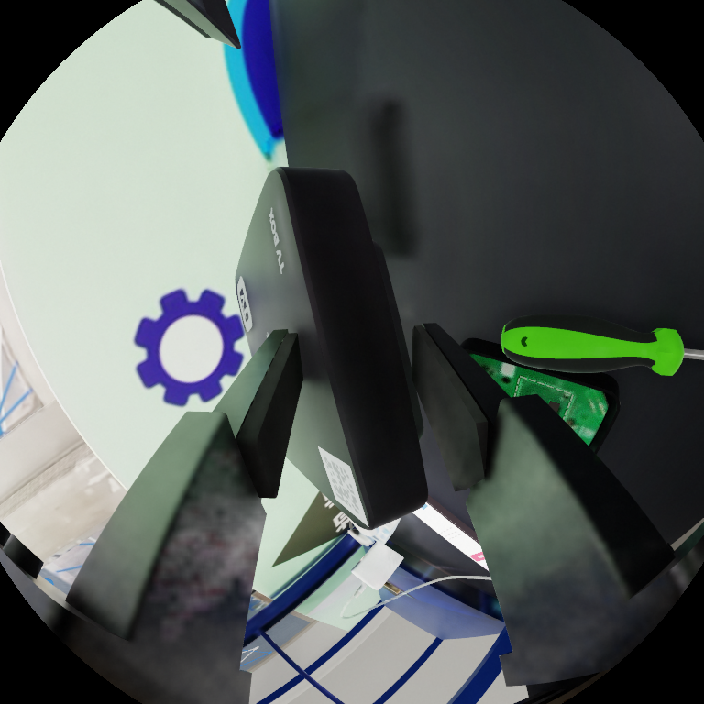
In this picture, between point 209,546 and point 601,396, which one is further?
point 601,396

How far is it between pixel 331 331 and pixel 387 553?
1.478 feet

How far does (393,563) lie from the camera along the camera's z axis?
353 mm

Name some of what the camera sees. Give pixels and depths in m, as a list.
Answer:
- white charging cable [362,585]: 0.333 m
- screwdriver [574,352]: 0.101 m
- white charger plug [371,562]: 0.354 m
- black box [332,272]: 0.062 m

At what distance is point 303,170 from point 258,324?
0.07 metres

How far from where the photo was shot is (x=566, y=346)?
0.339 ft

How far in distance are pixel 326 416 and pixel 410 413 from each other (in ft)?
0.07

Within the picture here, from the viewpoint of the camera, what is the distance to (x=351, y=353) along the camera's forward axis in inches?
2.51

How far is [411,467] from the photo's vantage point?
70 mm

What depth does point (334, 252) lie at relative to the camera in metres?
0.06

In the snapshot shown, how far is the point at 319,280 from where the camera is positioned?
0.06 m

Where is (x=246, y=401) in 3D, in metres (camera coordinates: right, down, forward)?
(-0.018, 0.008, 0.044)

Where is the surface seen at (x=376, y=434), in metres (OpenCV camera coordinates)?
(0.006, 0.020, 0.066)

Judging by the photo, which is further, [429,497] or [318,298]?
[429,497]

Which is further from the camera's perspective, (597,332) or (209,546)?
(597,332)

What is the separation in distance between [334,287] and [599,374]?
15.1 cm

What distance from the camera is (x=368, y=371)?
0.07 m

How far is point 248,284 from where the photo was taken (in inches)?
4.56
